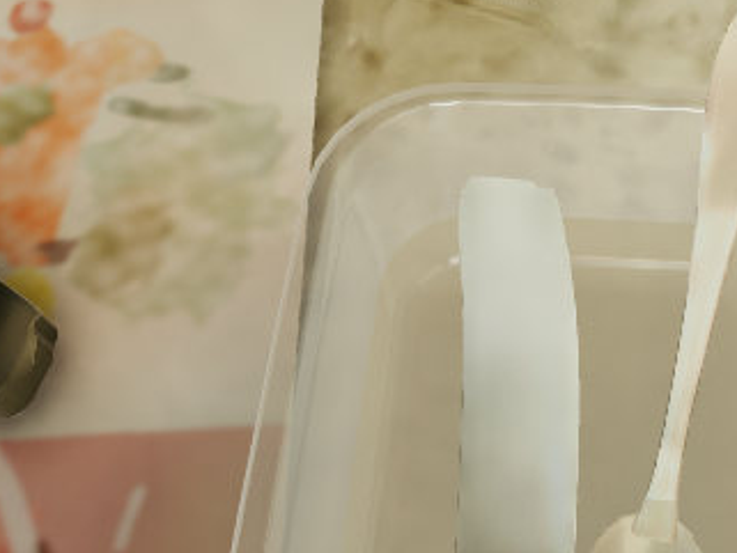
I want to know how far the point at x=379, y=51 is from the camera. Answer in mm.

approximately 241 mm

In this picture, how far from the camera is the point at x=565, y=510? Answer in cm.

approximately 11.4 cm

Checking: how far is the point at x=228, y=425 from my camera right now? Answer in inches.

approximately 7.7 in

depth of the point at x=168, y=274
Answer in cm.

approximately 21.4 cm

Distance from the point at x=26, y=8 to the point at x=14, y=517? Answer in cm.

approximately 13.6 cm

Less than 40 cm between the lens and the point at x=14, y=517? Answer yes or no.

yes

